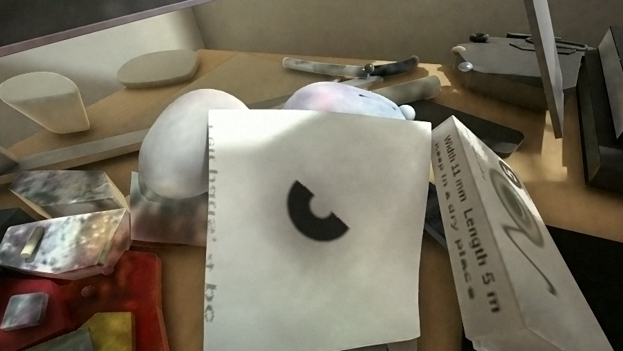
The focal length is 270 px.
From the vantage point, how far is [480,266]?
0.070 meters

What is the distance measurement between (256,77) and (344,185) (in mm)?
213

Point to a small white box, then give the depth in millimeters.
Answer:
(501,320), 60 millimeters

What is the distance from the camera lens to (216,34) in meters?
0.485

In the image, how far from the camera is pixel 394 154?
0.111m

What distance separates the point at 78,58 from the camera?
0.347m

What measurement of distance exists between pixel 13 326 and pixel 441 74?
303mm

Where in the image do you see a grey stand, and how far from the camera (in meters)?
[518,60], 0.210 meters

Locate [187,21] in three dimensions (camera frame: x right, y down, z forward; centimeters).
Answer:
(-21.3, -26.4, 47.0)

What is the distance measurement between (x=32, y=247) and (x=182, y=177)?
66 mm

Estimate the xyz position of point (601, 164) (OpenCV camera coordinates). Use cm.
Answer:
(13.7, -0.5, 12.6)

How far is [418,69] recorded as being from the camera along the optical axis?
0.834ft

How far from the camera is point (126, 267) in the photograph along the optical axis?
0.407 feet

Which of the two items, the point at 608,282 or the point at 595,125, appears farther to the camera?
the point at 595,125

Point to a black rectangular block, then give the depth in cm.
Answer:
(606, 156), 12.9 cm

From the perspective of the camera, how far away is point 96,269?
0.393 feet

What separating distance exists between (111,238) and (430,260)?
0.138m

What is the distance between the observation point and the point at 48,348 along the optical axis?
0.099m

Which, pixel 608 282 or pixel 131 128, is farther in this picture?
pixel 131 128

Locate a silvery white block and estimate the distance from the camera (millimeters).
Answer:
[29,254], 111 millimeters
